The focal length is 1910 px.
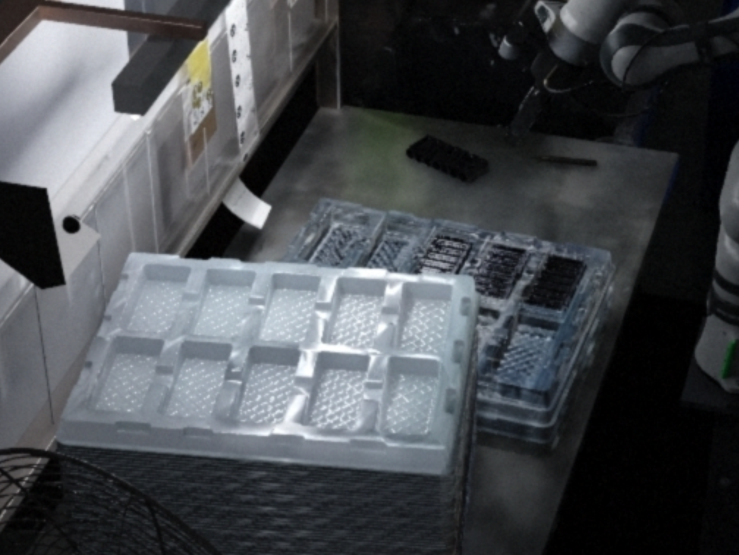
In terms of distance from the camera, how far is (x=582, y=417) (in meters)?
3.015

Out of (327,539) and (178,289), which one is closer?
(327,539)

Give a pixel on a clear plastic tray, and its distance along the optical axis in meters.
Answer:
(513, 338), 3.024 meters

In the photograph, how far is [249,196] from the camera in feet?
11.131

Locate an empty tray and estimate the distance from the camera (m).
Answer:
(151, 370), 2.655 m

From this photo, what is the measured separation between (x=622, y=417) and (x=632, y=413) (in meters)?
0.023

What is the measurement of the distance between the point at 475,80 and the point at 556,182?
0.681 m

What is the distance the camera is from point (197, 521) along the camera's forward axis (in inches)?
102.00

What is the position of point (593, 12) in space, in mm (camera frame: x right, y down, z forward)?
(331, -391, 2822)

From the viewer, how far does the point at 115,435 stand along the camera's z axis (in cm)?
252.8

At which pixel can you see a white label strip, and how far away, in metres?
(244, 121), 3.251 metres

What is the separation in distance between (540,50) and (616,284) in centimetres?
56.8

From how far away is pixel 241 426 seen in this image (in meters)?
2.511

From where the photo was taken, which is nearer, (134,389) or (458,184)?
(134,389)

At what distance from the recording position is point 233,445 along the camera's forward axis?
8.233ft

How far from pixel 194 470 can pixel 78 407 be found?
6.97 inches

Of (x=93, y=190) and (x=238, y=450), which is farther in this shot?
(x=93, y=190)

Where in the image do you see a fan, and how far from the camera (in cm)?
[78, 549], 196.5 cm

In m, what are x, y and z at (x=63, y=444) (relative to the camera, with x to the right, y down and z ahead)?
(-0.408, 0.222, 2.544)

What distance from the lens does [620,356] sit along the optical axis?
3.607m

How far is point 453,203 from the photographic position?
352.1 cm
